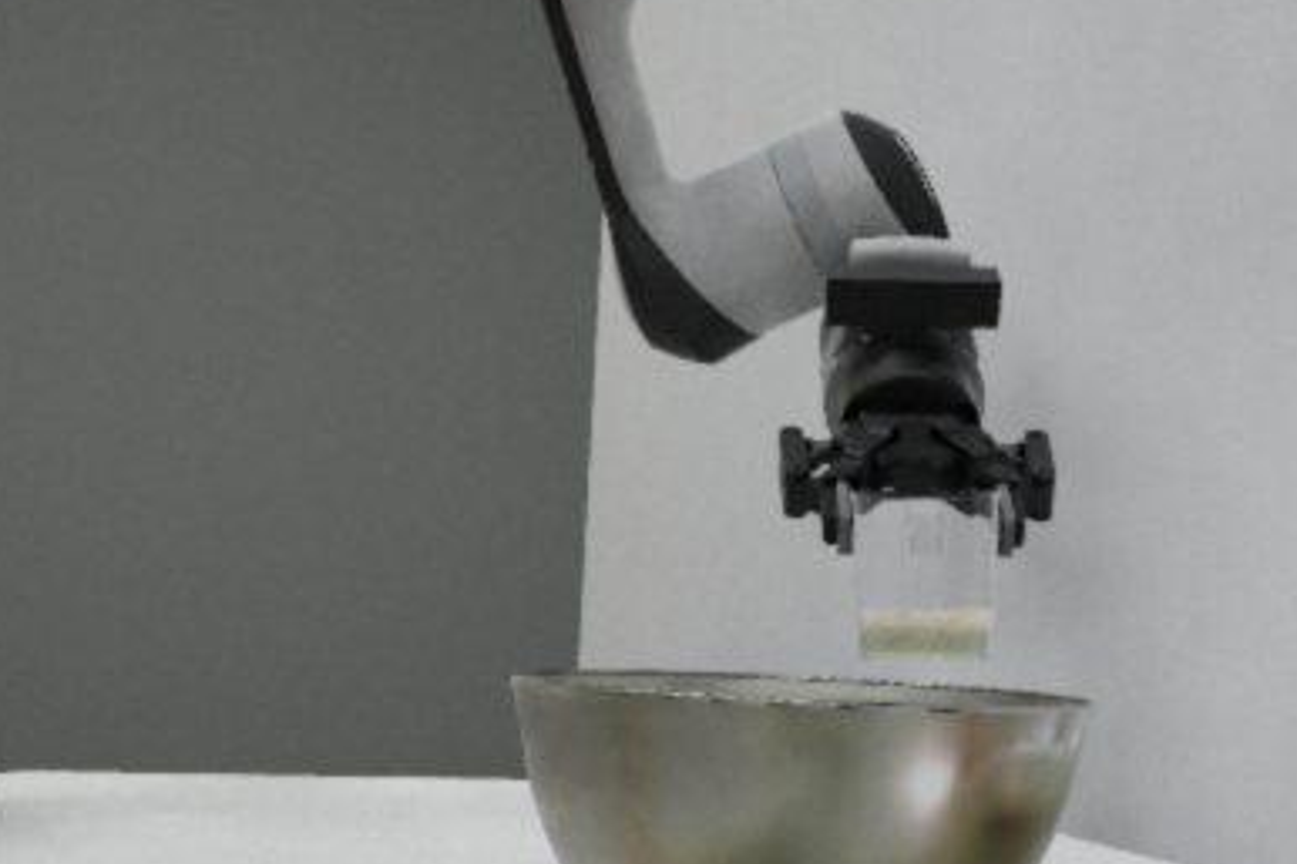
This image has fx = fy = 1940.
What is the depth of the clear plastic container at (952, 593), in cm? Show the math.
Actual span ≈ 7.7 cm
Edge pixels: (924, 491), (924, 658)
Apparent span = 658 - 491 = 167 px
Distance = focal length * actual span / apparent span = 1940 * 7.7 / 167 = 89.4 cm
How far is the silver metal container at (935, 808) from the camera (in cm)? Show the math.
Actual span ≈ 18.0 cm
Edge pixels: (534, 804), (1058, 829)
Apparent span = sqrt((1058 - 534)^2 + (829 - 804)^2) = 525 px
Distance = focal length * actual span / apparent span = 1940 * 18.0 / 525 = 66.5 cm
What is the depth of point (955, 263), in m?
1.018
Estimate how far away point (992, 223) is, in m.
1.246
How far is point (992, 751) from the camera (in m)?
0.635
